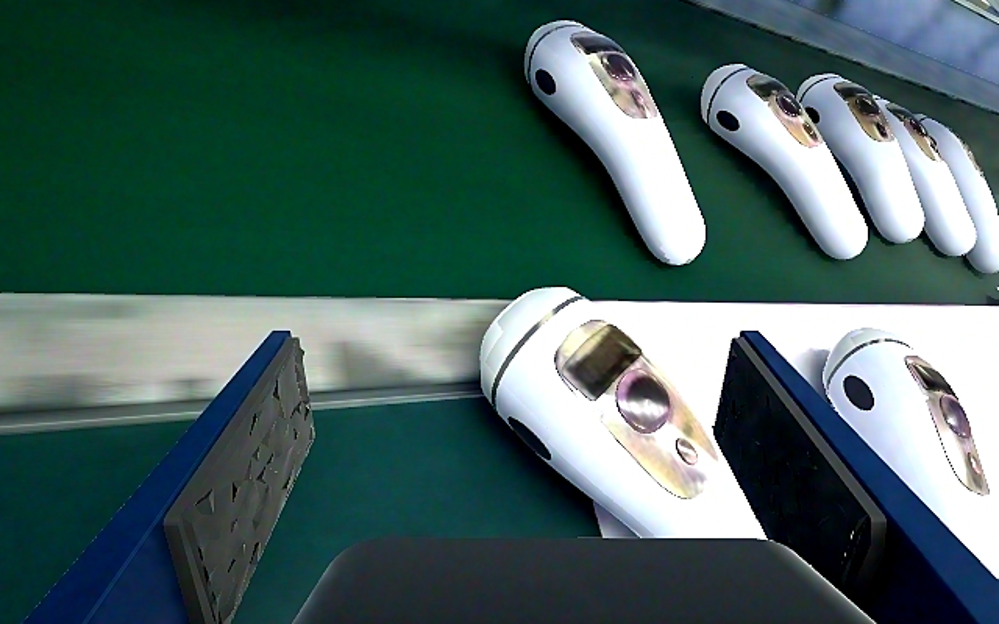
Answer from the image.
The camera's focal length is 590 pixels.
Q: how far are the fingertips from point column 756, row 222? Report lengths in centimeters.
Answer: 40.1 cm
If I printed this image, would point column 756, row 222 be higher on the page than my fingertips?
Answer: yes
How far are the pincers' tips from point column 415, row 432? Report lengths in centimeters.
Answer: 12.9 cm
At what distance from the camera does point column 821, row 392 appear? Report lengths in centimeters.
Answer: 37.0 cm
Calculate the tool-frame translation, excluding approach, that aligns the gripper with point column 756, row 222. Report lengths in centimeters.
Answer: right: 19.9 cm and down: 6.8 cm
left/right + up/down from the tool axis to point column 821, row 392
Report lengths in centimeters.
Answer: right: 20.0 cm and down: 13.7 cm
